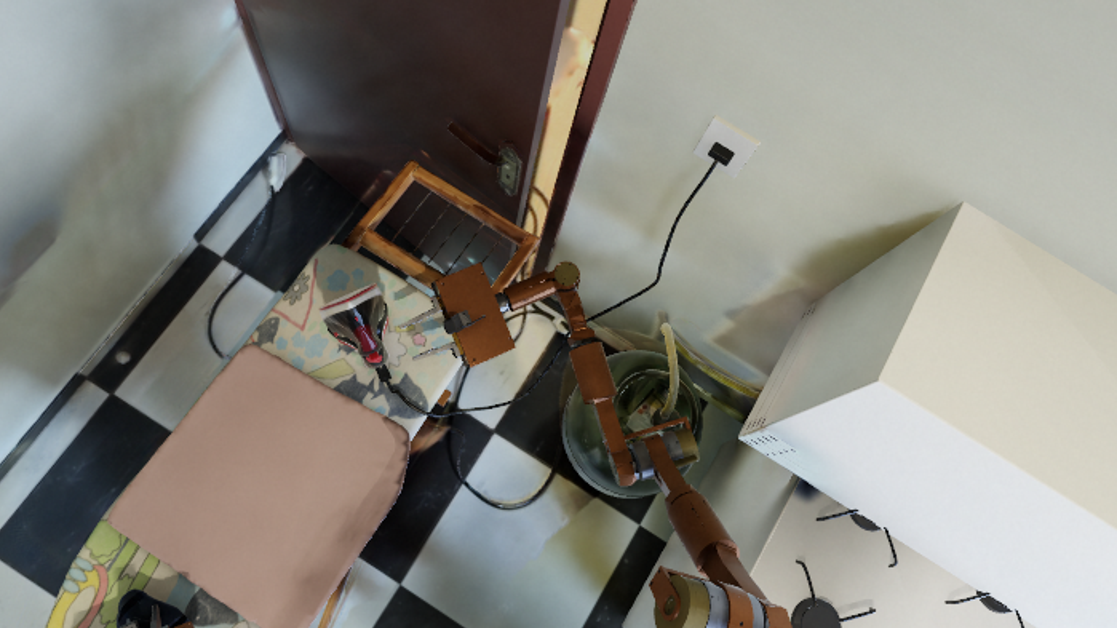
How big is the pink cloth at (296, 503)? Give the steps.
Physical span: about 37.4 cm
Edges: (179, 421), (362, 550)
Span in pixels = sqrt((362 - 179)^2 + (550 - 421)^2) = 224 px
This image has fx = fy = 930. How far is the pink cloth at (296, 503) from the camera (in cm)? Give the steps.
Depth = focal length * physical span / span in pixels = 930 * 37.4 / 224 = 155.3 cm
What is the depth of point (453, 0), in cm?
126.0
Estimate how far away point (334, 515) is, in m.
1.529
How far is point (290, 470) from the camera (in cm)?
154.3
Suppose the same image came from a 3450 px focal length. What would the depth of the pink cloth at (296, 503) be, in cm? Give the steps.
Depth = focal length * physical span / span in pixels = 3450 * 37.4 / 224 = 576.0 cm
